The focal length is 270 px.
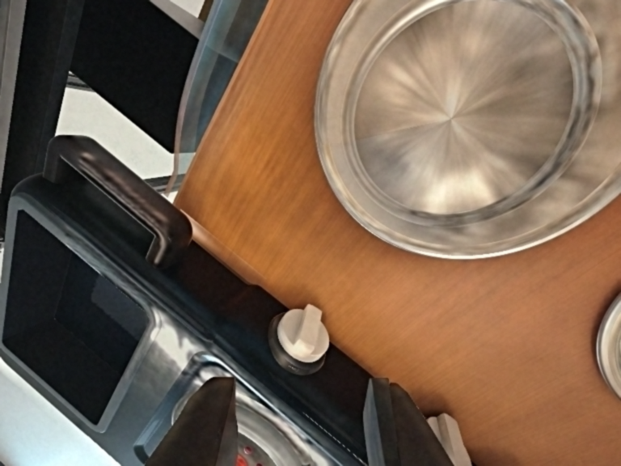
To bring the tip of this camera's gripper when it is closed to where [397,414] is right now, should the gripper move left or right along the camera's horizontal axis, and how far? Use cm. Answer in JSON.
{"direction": "right", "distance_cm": 2.6}

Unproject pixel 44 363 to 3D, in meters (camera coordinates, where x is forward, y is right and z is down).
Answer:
(0.196, -0.193, 0.095)

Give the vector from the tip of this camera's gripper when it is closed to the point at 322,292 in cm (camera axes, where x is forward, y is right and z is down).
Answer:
(6.2, 0.9, -2.3)

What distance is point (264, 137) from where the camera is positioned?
13.5 centimetres

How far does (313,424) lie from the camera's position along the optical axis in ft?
0.406

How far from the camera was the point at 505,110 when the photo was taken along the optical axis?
0.335 feet

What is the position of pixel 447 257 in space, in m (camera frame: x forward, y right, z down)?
(0.098, 0.050, 0.009)

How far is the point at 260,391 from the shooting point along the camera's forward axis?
12.8cm

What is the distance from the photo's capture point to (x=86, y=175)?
0.425 ft

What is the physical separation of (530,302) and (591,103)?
8.1 cm

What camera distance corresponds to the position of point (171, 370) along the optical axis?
143 millimetres

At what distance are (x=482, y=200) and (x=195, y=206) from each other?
5.84 inches

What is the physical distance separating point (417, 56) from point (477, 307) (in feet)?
0.373

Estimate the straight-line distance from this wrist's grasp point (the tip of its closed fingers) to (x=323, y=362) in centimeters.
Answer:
5.2

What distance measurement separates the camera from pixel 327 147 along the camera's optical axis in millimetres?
99

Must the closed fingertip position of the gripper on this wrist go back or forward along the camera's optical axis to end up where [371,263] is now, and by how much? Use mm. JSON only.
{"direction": "forward", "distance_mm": 48}

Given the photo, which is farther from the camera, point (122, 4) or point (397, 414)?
point (122, 4)

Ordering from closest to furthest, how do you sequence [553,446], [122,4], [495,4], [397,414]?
[397,414], [495,4], [553,446], [122,4]

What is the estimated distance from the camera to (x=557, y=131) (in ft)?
0.327

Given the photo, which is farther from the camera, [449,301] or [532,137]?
[449,301]

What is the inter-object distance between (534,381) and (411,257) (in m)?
0.085

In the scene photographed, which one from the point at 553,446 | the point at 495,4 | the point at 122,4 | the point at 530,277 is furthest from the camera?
the point at 122,4

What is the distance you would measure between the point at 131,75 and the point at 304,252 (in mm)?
428

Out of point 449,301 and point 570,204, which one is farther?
point 449,301

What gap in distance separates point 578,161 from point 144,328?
0.247 m

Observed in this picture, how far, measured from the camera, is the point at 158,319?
132 mm

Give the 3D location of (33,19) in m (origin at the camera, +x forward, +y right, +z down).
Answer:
(0.178, -0.183, -0.141)
